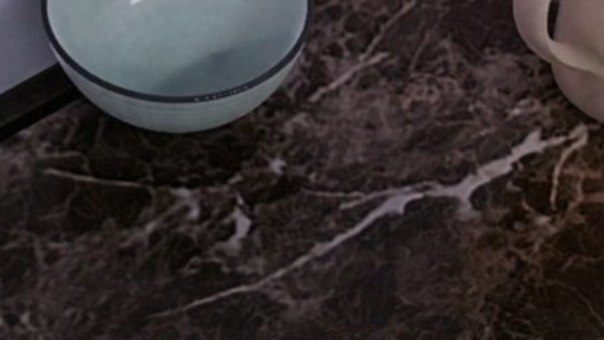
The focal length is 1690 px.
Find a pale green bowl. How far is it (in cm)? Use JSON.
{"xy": [144, 48], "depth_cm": 75.6}
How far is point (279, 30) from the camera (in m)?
0.739
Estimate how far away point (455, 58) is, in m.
0.780
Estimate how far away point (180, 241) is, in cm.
70.4
